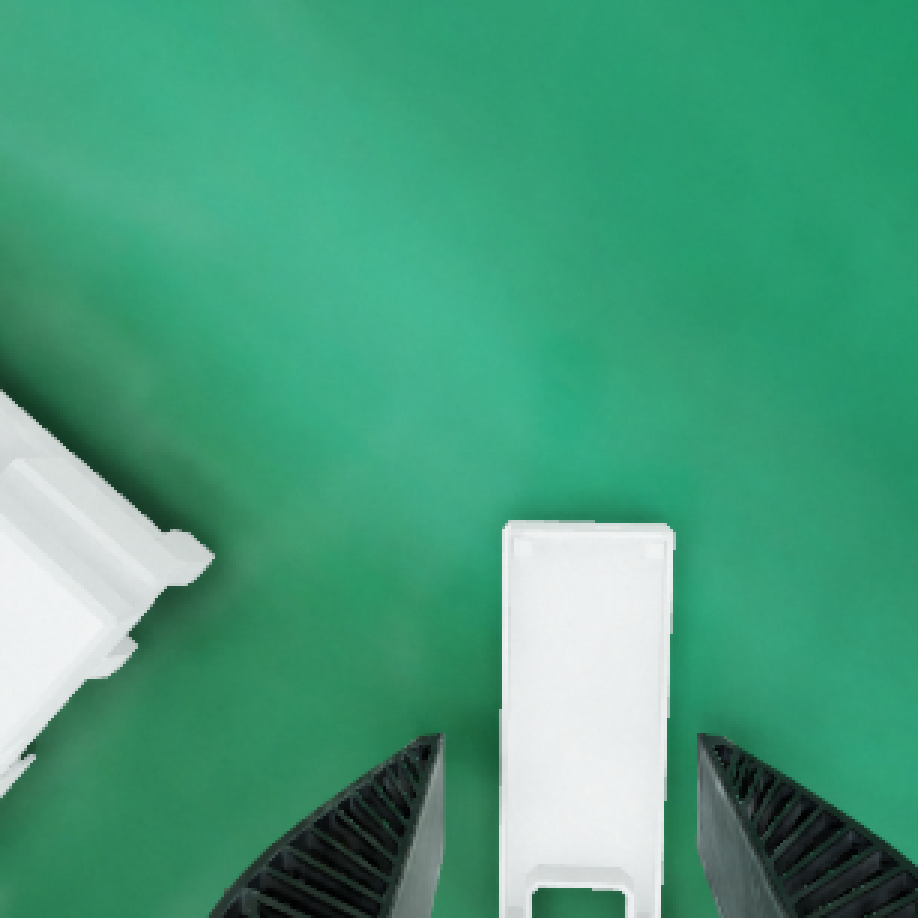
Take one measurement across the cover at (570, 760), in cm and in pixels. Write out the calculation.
Real size ≈ 3.8 cm
Edge pixels: (502, 759), (666, 762)
Size in pixels = √((666 - 502)² + (762 - 759)²) = 164 px
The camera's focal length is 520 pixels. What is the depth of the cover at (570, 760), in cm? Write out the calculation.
Depth = focal length × real size / size in pixels = 520 × 3.8 / 164 = 12.0 cm
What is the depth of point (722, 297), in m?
0.12
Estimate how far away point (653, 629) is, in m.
0.12
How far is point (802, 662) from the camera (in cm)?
12.2
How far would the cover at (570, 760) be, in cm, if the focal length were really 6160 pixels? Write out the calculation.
Depth = focal length × real size / size in pixels = 6160 × 3.8 / 164 = 142.7 cm
